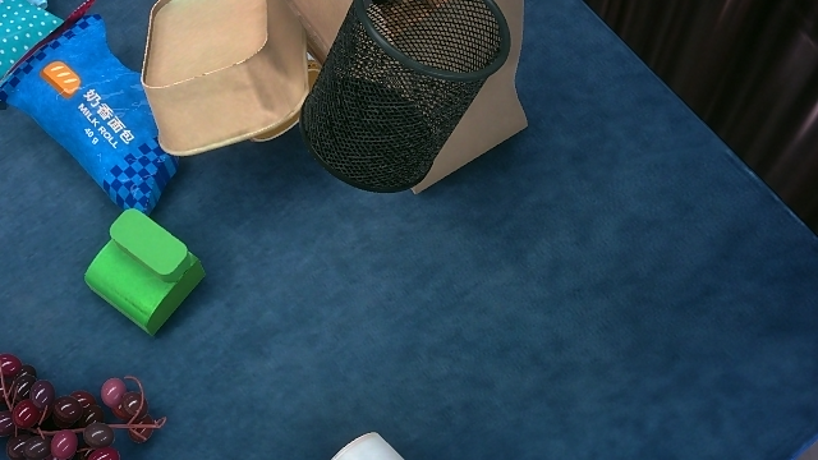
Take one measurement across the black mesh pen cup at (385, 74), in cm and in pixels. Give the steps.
Real size ≈ 7.8 cm
Opposite edges: (331, 48), (464, 113)
Size in the image = sqrt((464 - 331)^2 + (113 - 48)^2) = 148 px
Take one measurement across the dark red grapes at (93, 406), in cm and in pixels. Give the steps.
Real size ≈ 10.1 cm
Opposite edges: (7, 406), (147, 406)
Size in the image = 147 - 7 = 140 px
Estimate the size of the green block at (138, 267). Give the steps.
Real size ≈ 7.1 cm
Opposite edges: (107, 243), (182, 301)
Size in the image = sqrt((182 - 107)^2 + (301 - 243)^2) = 95 px
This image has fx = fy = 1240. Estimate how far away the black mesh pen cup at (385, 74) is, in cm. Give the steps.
Depth = focal length * real size / size in the image = 1240 * 7.8 / 148 = 65.4 cm
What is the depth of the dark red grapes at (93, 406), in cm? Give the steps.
Depth = focal length * real size / size in the image = 1240 * 10.1 / 140 = 89.5 cm
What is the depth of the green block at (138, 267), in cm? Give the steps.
Depth = focal length * real size / size in the image = 1240 * 7.1 / 95 = 92.7 cm
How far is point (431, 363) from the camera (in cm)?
93.1
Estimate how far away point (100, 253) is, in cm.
92.6
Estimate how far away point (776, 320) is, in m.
0.942
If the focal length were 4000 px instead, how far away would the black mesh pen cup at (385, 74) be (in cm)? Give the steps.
Depth = focal length * real size / size in the image = 4000 * 7.8 / 148 = 210.8 cm
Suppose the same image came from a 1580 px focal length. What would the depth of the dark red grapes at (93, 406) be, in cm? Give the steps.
Depth = focal length * real size / size in the image = 1580 * 10.1 / 140 = 114.0 cm
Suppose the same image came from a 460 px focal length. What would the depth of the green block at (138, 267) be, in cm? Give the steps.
Depth = focal length * real size / size in the image = 460 * 7.1 / 95 = 34.4 cm
